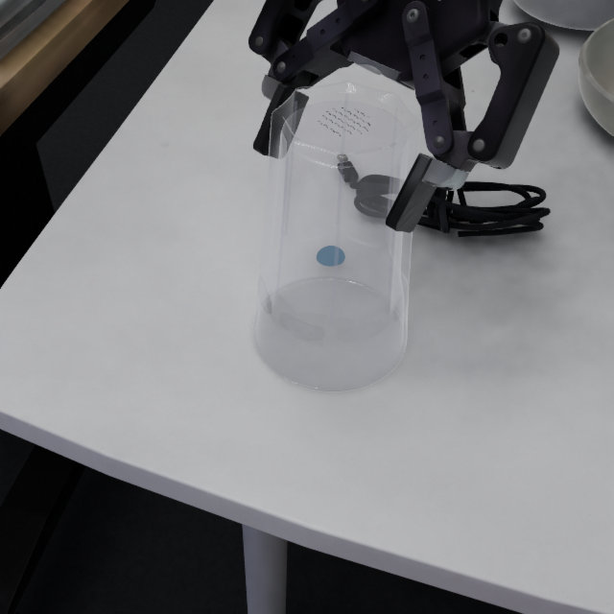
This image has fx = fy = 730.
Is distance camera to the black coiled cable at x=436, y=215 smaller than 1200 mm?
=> Yes.
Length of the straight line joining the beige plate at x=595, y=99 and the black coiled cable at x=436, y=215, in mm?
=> 195 mm.
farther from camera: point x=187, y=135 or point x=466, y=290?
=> Point x=187, y=135.
